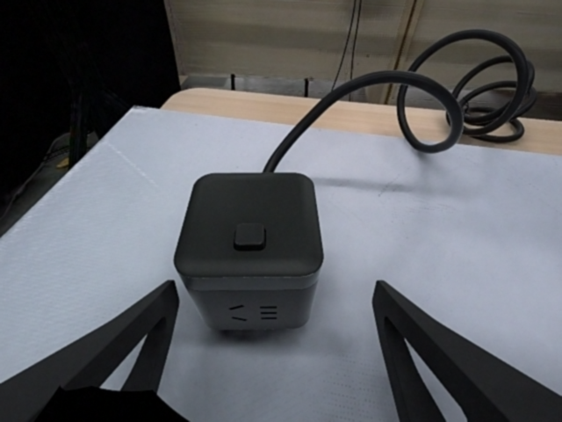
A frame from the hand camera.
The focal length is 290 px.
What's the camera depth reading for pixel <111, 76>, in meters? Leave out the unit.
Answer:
1.20
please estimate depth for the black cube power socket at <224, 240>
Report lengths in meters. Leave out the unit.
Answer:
0.12
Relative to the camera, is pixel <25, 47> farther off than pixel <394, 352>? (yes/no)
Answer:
Yes.
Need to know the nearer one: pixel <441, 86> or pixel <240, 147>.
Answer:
pixel <441, 86>
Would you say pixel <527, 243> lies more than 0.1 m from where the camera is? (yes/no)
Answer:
Yes.
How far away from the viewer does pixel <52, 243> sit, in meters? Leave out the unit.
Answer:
0.19
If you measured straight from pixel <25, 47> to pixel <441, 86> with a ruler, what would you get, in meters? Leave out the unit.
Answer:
1.52
